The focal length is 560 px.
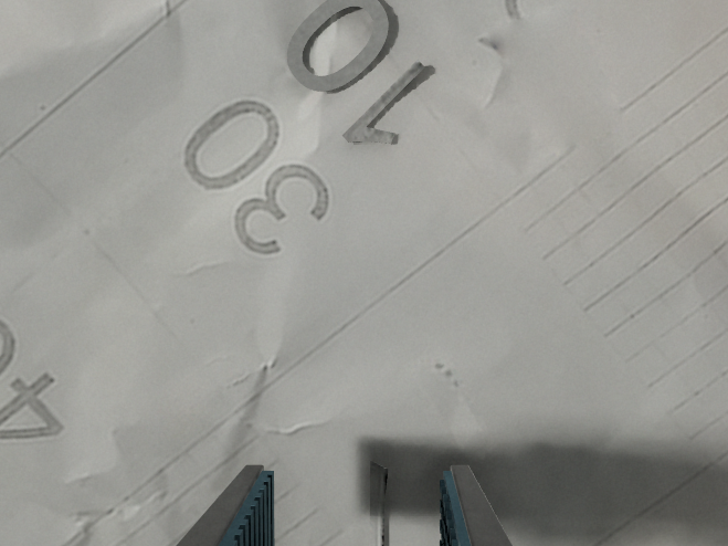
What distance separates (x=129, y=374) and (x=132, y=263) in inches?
1.33

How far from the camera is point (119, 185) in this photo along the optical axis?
166mm

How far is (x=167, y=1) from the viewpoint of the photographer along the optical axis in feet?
0.52

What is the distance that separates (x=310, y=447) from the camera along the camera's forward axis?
174 mm

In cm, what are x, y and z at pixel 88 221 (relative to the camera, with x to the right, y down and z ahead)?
(-8.0, -1.5, 16.8)

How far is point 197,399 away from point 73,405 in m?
0.04

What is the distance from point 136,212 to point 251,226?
0.03 metres

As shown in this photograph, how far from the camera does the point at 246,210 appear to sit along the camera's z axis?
16.6cm

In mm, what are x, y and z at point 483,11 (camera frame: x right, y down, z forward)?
(34, -74, 156)

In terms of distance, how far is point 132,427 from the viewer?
0.578ft

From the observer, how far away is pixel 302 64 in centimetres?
15.8

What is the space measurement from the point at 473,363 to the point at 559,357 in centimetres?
2.6

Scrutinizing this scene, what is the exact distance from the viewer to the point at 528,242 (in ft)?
0.54

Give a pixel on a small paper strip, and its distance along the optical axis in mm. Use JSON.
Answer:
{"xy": [378, 518], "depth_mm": 172}

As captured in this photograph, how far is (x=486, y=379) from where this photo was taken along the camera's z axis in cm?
16.8
